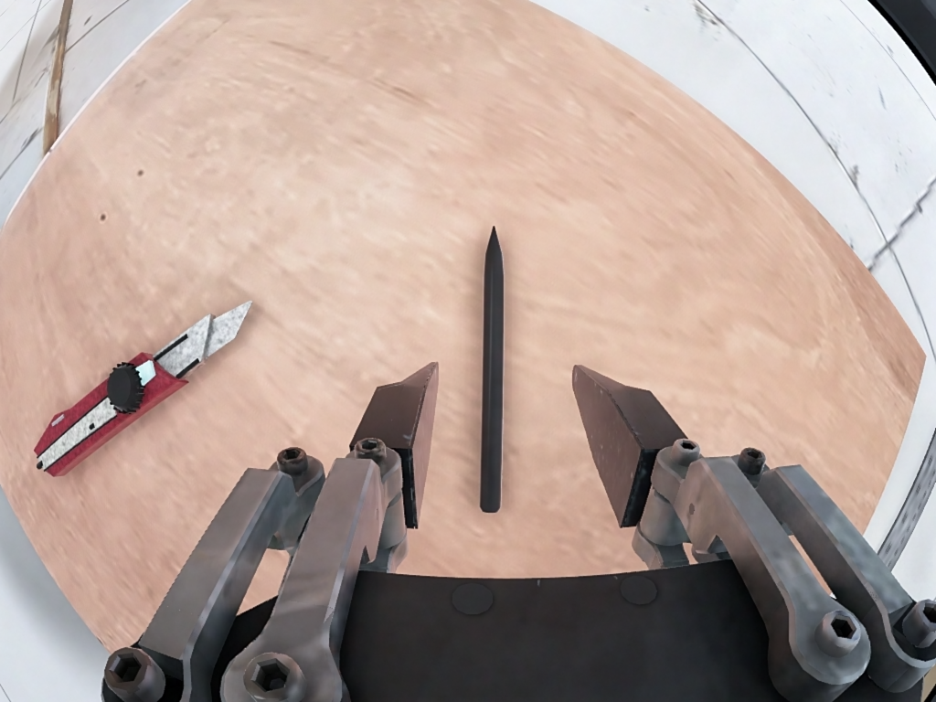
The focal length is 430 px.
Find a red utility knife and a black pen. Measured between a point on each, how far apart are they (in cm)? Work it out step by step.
Red utility knife: at (132, 379), depth ≈ 16.5 cm
Black pen: at (493, 353), depth ≈ 17.7 cm
Difference in the image plane ≈ 17.4 cm
Depth difference = 17.7 - 16.5 = 1.2 cm
Distance = sqrt(difference in the image plane^2 + depth difference^2) = sqrt(17.4^2 + 1.2^2) = 17.4 cm
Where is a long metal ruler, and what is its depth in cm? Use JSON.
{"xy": [895, 549], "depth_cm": 17.0}
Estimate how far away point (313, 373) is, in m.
0.185
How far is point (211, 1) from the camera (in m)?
0.227
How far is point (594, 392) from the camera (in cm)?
10.9
